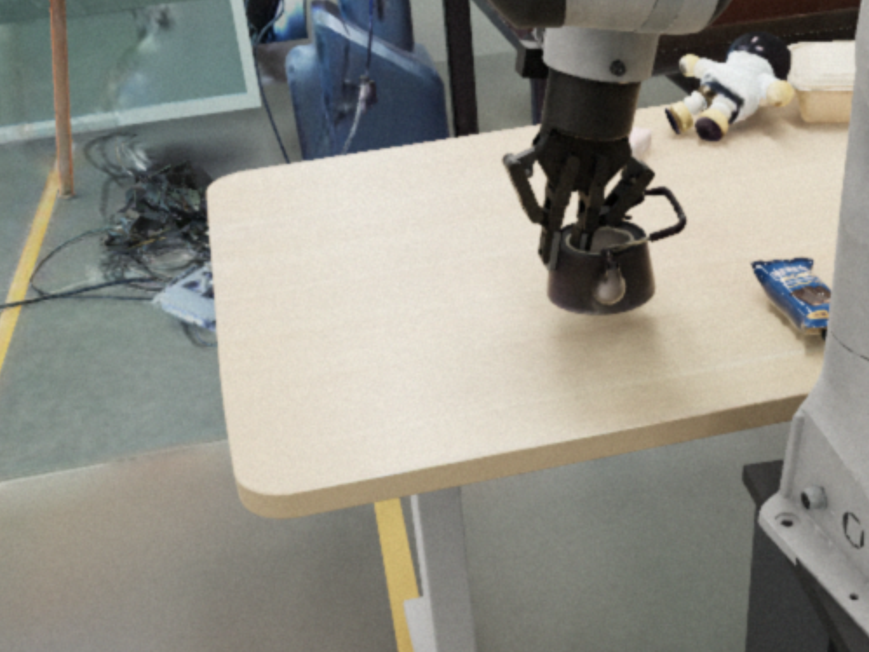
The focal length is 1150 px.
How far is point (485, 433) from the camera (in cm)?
90.9
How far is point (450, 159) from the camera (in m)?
1.417
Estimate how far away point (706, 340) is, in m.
1.001
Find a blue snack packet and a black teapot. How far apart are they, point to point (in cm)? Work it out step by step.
Blue snack packet: at (791, 295), depth ≈ 100.4 cm
Black teapot: at (626, 248), depth ≈ 98.4 cm
Offset across the image ≈ 15.2 cm
Depth offset = 100.4 - 98.4 = 2.0 cm
Straight-line distance = √(offset across the image² + depth offset²) = √(15.2² + 2.0²) = 15.3 cm
